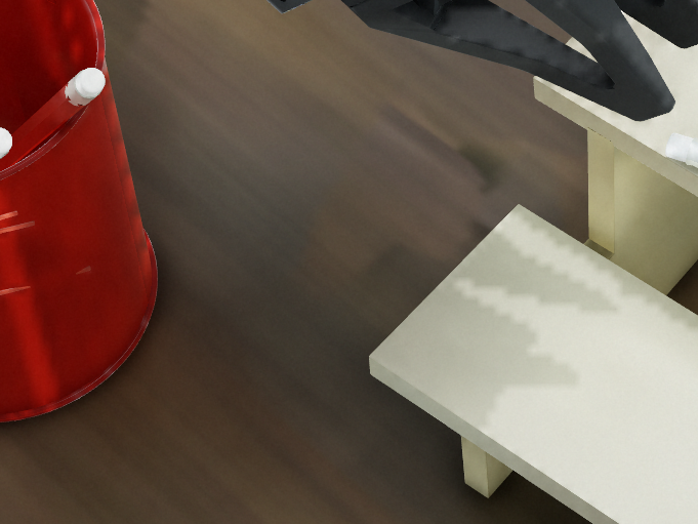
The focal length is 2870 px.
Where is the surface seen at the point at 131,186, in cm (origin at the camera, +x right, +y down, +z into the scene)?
(-6.7, -2.3, 88.5)

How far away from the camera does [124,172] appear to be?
2.854ft

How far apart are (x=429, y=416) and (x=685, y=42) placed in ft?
0.625

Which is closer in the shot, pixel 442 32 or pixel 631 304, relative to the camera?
pixel 442 32

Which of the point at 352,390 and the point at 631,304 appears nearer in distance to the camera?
the point at 631,304

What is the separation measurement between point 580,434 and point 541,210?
0.468 feet

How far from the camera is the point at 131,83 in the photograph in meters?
0.975

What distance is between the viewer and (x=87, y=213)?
846mm

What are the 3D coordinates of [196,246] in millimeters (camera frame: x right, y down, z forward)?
(-50, -5, 933)

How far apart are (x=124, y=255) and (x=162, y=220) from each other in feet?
0.194

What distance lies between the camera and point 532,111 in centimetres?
95.1

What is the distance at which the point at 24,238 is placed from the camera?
83.1 cm

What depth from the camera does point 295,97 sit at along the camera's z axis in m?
0.965

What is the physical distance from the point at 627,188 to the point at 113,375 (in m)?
0.184

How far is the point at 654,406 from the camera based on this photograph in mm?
805

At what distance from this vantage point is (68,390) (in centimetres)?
89.9
